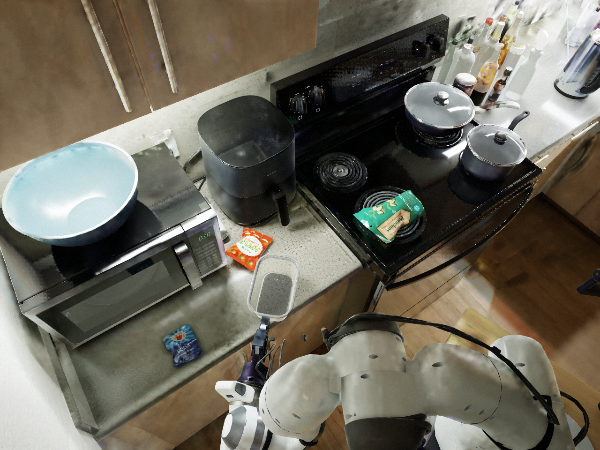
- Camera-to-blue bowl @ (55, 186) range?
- 41.0 inches
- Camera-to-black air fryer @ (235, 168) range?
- 45.4 inches
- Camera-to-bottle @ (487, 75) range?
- 64.6 inches
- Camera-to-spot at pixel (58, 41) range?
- 25.0 inches
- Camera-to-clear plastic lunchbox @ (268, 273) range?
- 50.4 inches
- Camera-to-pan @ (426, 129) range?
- 59.8 inches
